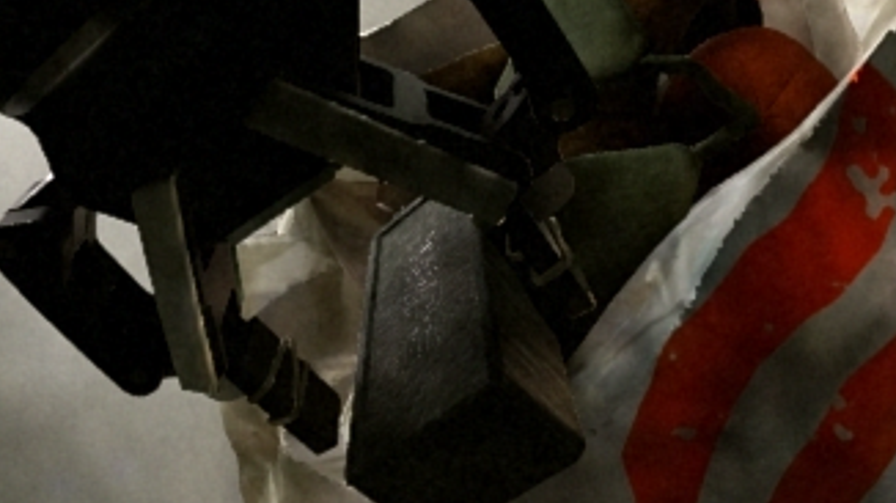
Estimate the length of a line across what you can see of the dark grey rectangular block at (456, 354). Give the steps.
True size ≈ 5.7 cm
Edge pixels: (349, 419), (535, 307)
Size in the image = √((535 - 349)² + (419 - 307)²) = 217 px
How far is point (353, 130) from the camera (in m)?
0.134
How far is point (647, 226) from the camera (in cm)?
20.1
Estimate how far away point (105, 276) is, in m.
0.169
